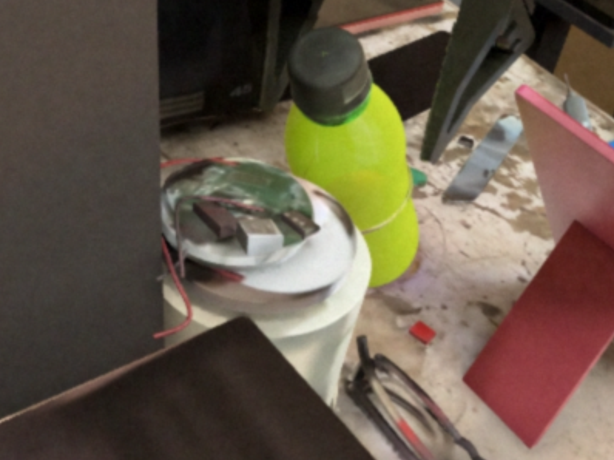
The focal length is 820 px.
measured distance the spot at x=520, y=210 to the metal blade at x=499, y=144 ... 7cm.
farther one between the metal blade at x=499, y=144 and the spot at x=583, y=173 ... The metal blade at x=499, y=144.
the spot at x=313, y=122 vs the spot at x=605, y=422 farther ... The spot at x=605, y=422.
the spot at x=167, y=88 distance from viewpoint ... 51cm.
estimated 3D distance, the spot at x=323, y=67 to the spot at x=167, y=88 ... 21cm.
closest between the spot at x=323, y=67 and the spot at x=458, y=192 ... The spot at x=323, y=67.
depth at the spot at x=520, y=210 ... 54cm.
